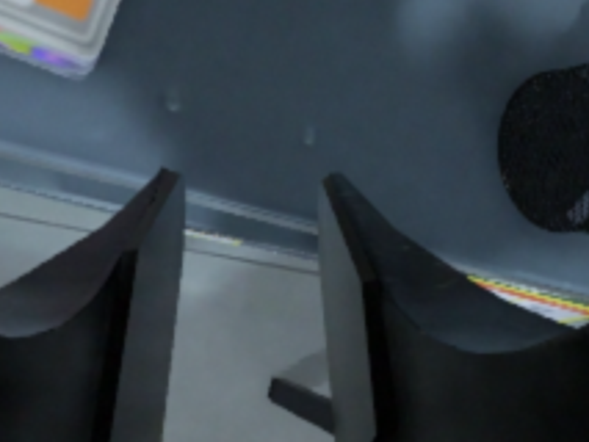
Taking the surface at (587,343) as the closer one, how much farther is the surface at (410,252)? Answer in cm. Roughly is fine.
Looks like 6 centimetres.
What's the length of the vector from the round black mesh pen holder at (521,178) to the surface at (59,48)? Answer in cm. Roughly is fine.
Around 23 centimetres.
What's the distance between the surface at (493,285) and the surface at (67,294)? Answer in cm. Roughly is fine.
It comes to 34 centimetres.
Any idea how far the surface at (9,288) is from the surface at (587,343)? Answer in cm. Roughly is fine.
7 centimetres or so.
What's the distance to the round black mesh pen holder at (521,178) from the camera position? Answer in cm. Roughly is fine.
Maybe 35 centimetres.
